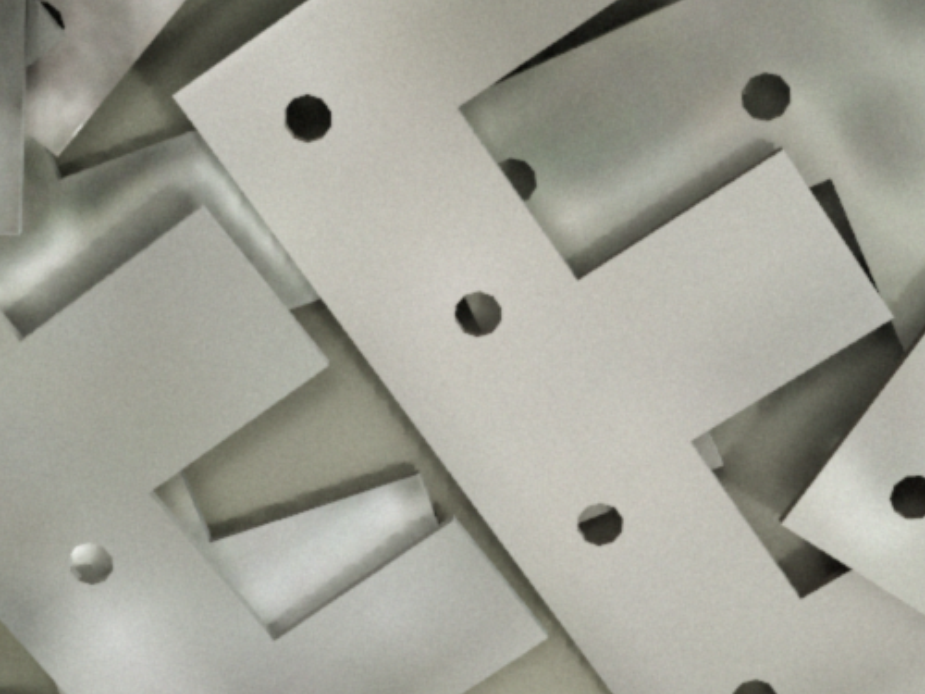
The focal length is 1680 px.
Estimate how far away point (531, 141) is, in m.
0.176
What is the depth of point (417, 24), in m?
0.170
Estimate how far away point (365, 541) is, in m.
0.188
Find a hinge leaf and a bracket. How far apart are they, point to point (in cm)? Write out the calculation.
Hinge leaf: pixel (187, 674), depth ≈ 19.0 cm
Bracket: pixel (378, 204), depth ≈ 17.6 cm
Offset in the image plane ≈ 5.7 cm
Depth offset = 19.0 − 17.6 = 1.4 cm
Straight-line distance = √(offset in the image plane² + depth offset²) = √(5.7² + 1.4²) = 5.9 cm
